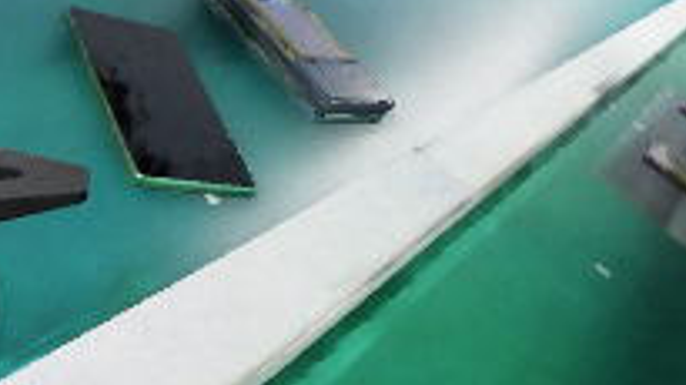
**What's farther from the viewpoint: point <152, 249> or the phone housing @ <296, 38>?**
phone housing @ <296, 38>

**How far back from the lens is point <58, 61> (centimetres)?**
57.7

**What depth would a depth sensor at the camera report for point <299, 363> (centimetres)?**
48.3

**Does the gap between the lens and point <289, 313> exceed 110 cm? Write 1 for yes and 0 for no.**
0

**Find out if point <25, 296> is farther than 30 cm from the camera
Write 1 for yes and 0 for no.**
1

